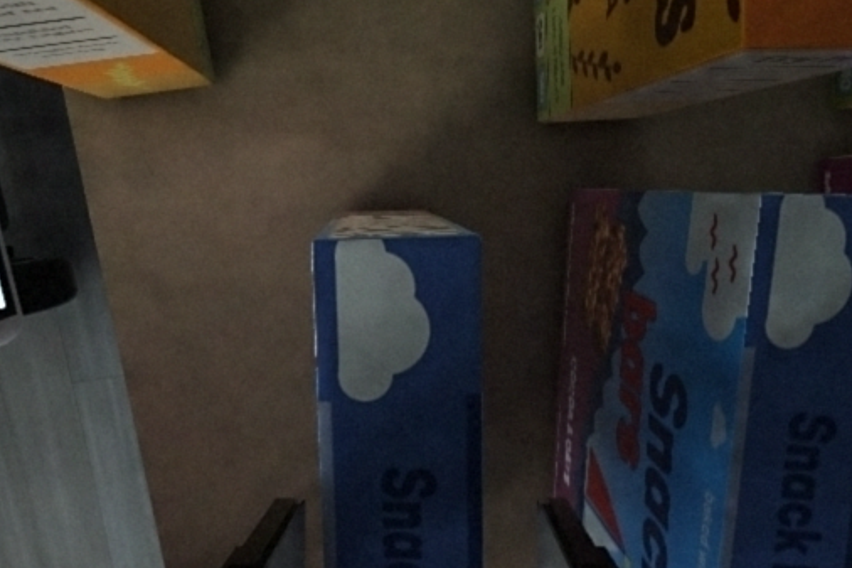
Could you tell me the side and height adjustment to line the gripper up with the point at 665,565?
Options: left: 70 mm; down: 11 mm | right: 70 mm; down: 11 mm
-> right: 70 mm; down: 11 mm
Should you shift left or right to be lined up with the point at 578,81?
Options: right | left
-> right
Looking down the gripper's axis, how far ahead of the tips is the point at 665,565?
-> 16 mm
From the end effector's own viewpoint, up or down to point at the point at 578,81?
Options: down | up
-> up
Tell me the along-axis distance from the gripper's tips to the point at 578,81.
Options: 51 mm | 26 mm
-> 51 mm
